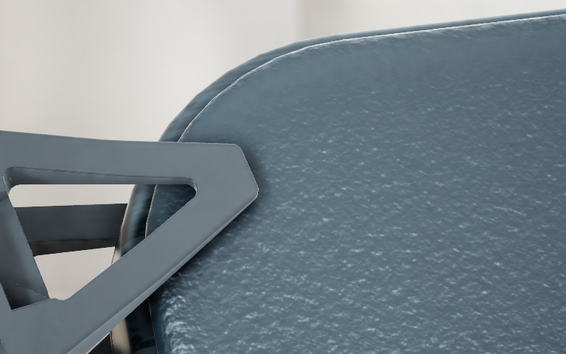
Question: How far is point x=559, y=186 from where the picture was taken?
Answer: 59.5 centimetres.

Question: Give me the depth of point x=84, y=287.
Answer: 55.3 centimetres.

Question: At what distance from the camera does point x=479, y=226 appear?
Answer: 58.6 centimetres.

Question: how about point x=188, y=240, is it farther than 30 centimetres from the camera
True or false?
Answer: True.

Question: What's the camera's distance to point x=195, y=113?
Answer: 60.0 centimetres.

